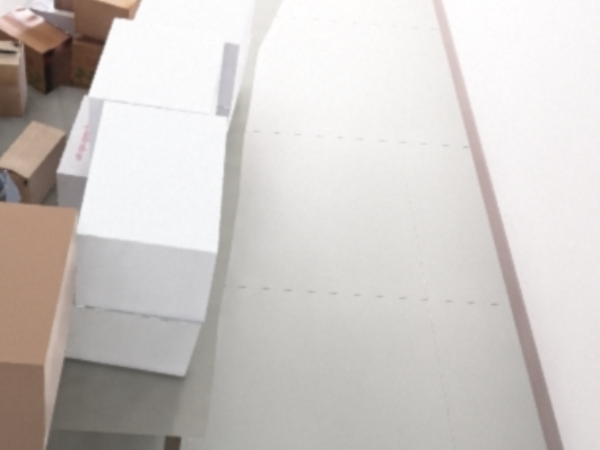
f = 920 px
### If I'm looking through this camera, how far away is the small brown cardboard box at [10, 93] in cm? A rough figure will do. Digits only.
273

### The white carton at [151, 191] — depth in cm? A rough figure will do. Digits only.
203

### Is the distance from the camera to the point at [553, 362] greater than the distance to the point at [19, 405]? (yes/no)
Yes

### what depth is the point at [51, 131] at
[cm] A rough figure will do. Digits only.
257

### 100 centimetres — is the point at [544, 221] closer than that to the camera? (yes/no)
No

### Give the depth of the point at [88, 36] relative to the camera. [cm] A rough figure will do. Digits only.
285

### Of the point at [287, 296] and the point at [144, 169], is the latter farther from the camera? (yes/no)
No

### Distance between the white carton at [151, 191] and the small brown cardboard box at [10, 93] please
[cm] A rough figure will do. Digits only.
94

